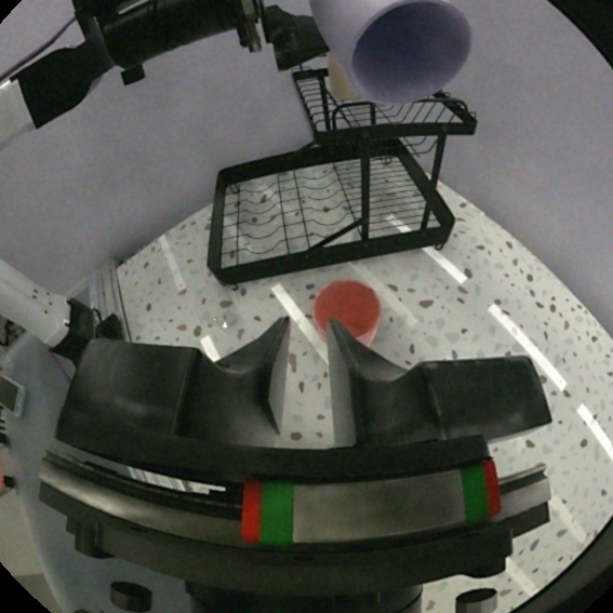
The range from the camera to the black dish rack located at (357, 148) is 0.55 metres.
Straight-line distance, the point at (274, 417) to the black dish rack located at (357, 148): 0.61 metres.
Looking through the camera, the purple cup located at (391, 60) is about 0.14 metres away.
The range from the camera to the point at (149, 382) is 0.03 metres.
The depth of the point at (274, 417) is 0.09 metres.
